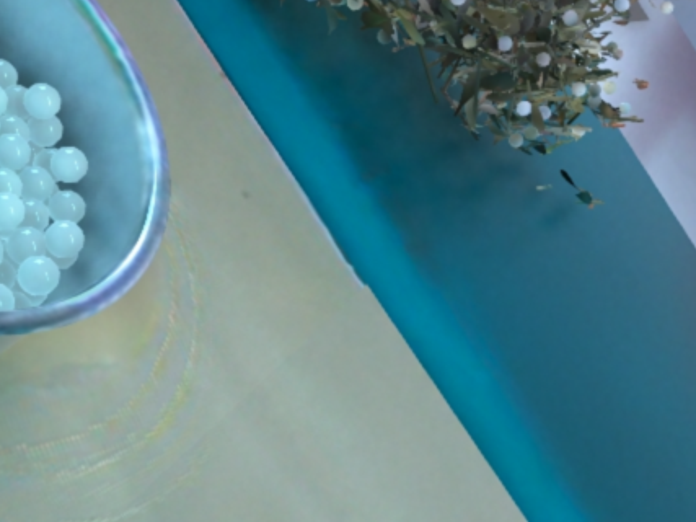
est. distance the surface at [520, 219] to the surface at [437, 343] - 8 inches
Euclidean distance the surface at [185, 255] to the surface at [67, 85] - 4 inches
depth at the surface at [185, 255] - 13 inches
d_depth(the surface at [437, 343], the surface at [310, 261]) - 3 inches
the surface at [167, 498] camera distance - 11 inches
